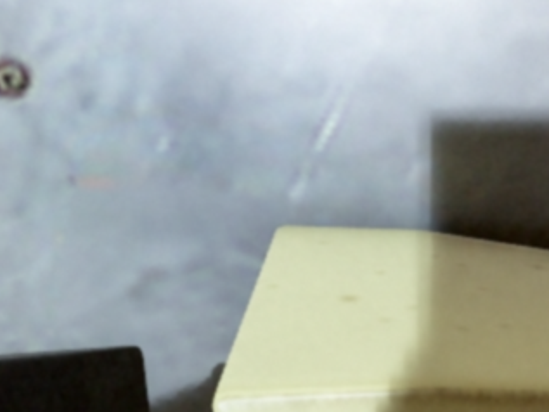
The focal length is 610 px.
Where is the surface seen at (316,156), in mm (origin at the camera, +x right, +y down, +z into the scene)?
(8, -9, 118)

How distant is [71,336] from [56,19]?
0.06 m

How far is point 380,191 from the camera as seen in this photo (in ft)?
0.38

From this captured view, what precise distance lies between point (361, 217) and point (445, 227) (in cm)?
1.7

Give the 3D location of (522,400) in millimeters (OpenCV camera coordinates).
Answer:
(27, 21, 62)

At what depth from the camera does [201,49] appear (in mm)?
118

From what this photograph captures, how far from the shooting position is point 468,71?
11.0 cm

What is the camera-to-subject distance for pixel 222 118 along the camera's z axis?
120 millimetres

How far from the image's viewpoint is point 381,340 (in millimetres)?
75

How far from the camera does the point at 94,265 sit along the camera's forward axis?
0.425 ft

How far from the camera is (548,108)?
0.11 metres

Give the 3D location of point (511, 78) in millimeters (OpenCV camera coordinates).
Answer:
(43, -23, 108)

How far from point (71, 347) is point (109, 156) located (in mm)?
40

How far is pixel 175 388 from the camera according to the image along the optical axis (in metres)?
0.13

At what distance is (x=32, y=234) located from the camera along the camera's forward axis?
0.430ft
